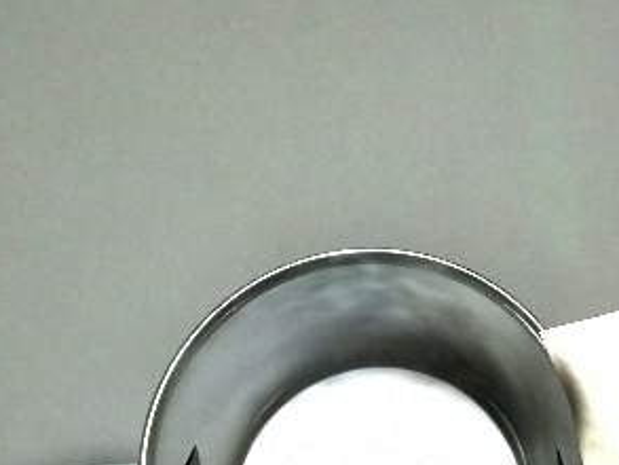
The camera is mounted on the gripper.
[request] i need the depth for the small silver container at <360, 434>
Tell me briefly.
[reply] It's about 157 millimeters away.
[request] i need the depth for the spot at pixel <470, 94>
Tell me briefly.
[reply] It's about 176 millimeters away.
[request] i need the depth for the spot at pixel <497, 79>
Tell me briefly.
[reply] It's about 175 millimeters away.
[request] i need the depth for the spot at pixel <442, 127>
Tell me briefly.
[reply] It's about 179 millimeters away.
